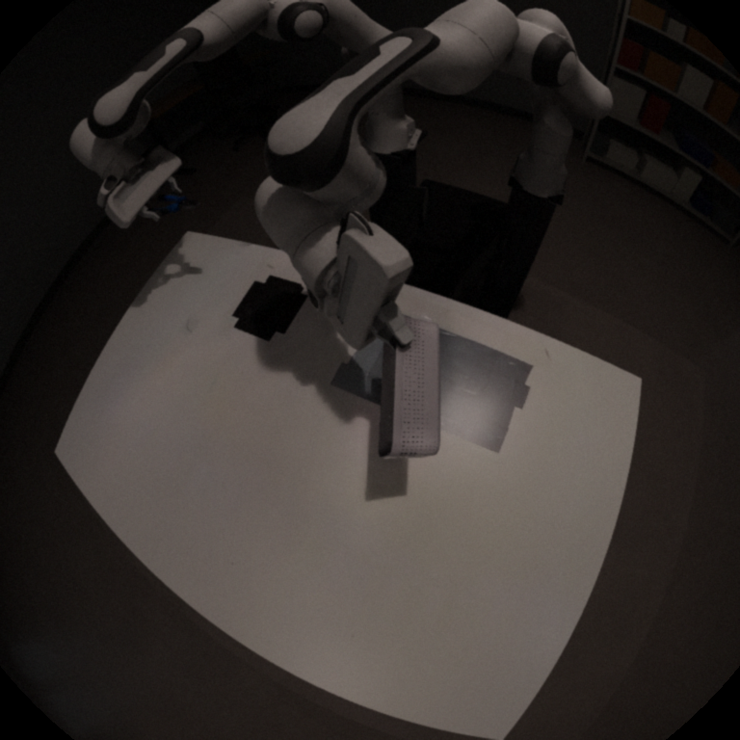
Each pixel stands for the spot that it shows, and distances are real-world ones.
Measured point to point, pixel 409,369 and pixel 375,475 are twenty centimetres apart.
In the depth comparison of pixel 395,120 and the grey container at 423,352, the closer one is the grey container at 423,352.
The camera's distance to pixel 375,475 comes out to forty-eight centimetres.
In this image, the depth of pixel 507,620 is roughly thirty-seven centimetres.
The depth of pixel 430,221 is one hundred twelve centimetres.
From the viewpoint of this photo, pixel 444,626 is thirty-eight centimetres away.
